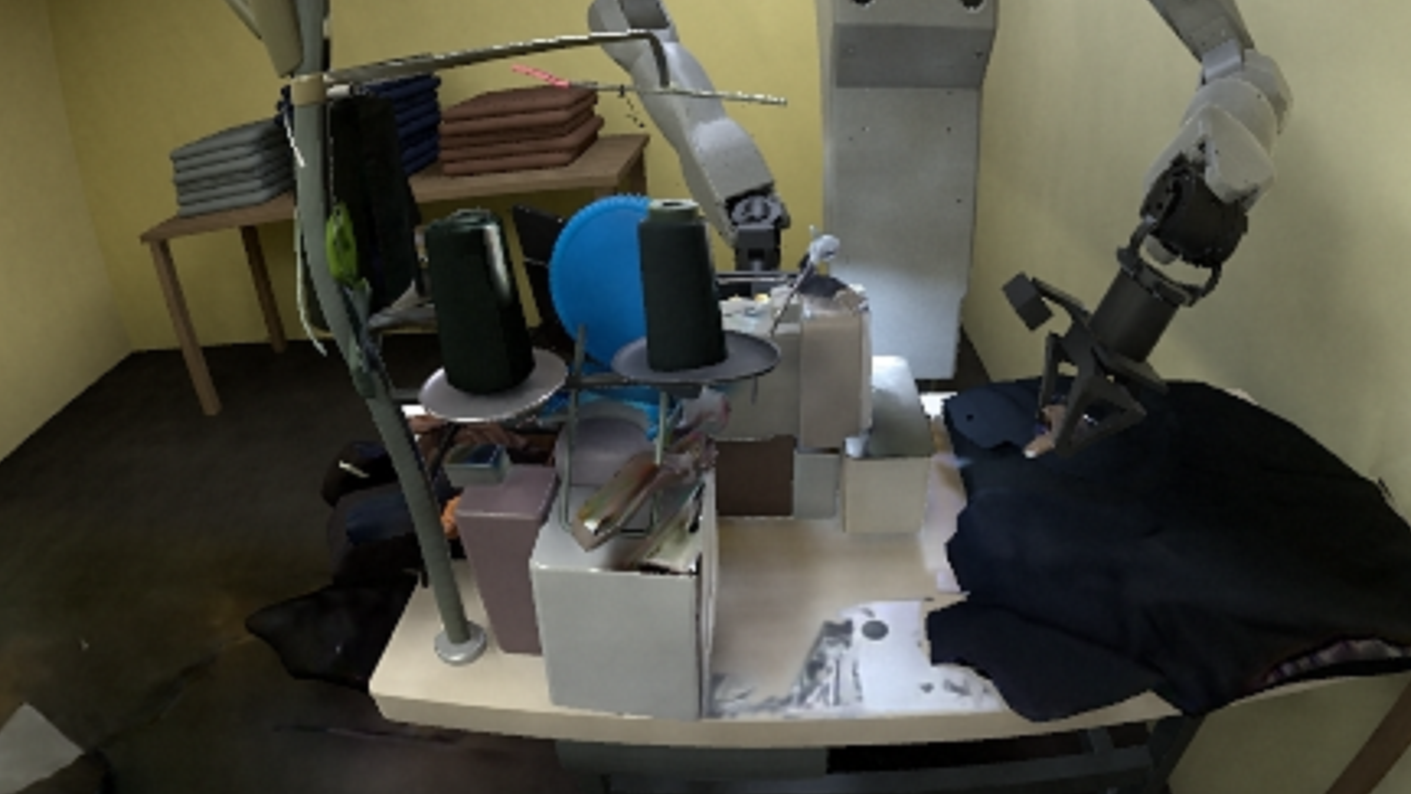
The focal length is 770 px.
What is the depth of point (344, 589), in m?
1.379
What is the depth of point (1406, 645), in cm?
45.3
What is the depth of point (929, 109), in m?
0.831
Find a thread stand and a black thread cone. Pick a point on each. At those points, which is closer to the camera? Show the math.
Thread stand: pixel (292, 34), depth: about 36.5 cm
Black thread cone: pixel (462, 305), depth: about 44.0 cm
Comparison: 36.5 < 44.0
Closer: thread stand
